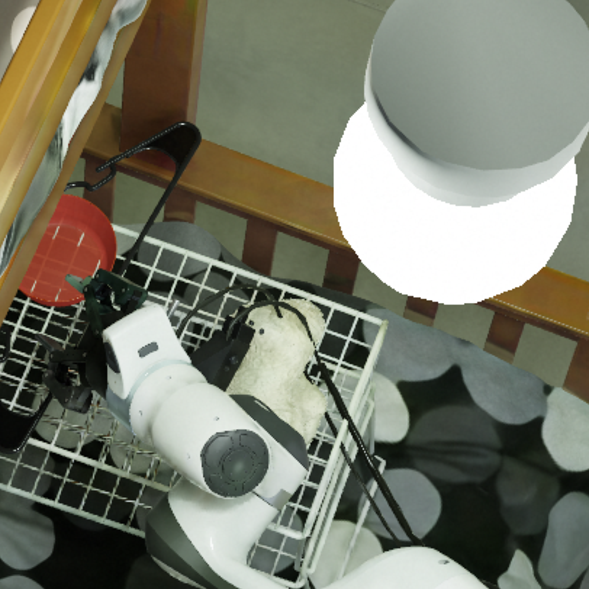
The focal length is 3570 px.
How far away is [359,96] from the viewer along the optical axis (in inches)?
200.43

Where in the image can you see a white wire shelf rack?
[47, 502]

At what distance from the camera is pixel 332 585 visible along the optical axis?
3.32m

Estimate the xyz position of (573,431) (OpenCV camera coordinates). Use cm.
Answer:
(32.0, 15.7, 408.9)

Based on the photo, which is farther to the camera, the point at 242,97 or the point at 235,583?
the point at 242,97

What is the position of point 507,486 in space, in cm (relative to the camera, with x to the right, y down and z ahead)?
(24.0, 21.7, 402.4)

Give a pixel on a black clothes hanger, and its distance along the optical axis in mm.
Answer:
(182,151), 3720 mm

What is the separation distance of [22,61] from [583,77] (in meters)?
0.83

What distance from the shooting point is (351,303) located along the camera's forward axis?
405.2 centimetres

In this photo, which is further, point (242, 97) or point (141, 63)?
point (242, 97)

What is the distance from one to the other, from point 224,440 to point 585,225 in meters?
1.80

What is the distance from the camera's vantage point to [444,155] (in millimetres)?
2253

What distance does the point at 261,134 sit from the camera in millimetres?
5051

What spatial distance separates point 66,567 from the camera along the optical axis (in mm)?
3897

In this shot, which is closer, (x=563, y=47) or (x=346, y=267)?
(x=563, y=47)

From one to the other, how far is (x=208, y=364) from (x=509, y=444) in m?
0.65

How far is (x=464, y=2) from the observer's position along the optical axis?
2302mm

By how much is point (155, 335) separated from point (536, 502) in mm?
814

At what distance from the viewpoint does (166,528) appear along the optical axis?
133.64 inches
